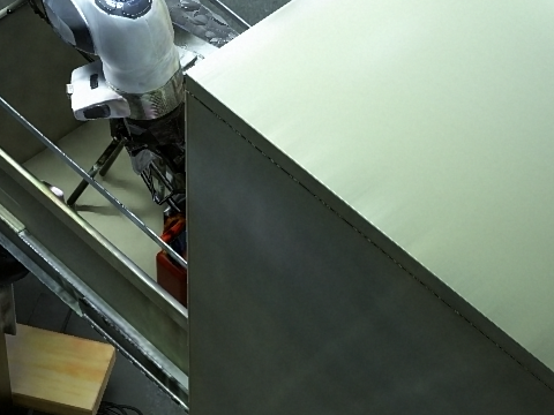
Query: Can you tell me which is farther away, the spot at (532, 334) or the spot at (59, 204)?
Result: The spot at (59, 204) is further.
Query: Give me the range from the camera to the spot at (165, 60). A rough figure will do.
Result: Maybe 292 centimetres.
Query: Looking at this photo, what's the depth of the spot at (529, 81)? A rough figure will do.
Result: About 266 centimetres from the camera.
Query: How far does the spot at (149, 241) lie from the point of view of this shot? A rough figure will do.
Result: 332 centimetres, roughly.
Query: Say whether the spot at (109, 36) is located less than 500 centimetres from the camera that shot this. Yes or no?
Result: Yes
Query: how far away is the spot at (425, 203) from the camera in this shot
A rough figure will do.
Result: Approximately 256 centimetres.
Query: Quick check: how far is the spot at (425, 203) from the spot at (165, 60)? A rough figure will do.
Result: Straight line: 48 centimetres.
